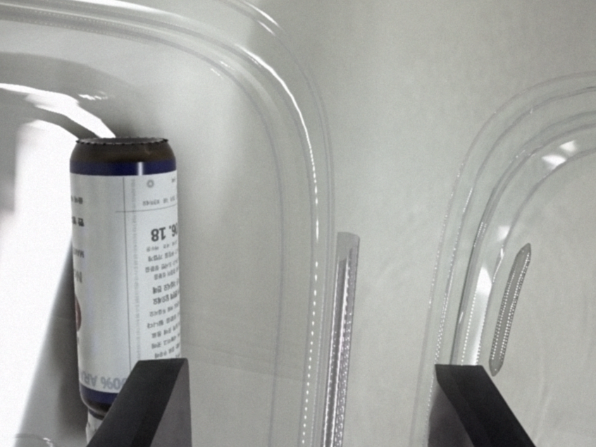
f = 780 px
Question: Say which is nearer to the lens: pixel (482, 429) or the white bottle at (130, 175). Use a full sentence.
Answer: Between pixel (482, 429) and the white bottle at (130, 175), the one that comes first in depth is pixel (482, 429).

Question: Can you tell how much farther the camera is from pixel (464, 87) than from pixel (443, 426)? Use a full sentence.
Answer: The additional distance from the camera to pixel (464, 87), beyond pixel (443, 426), is 6.1in.

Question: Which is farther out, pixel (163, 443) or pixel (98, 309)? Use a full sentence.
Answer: In this photo, of pixel (163, 443) and pixel (98, 309), the more distant one is pixel (98, 309).

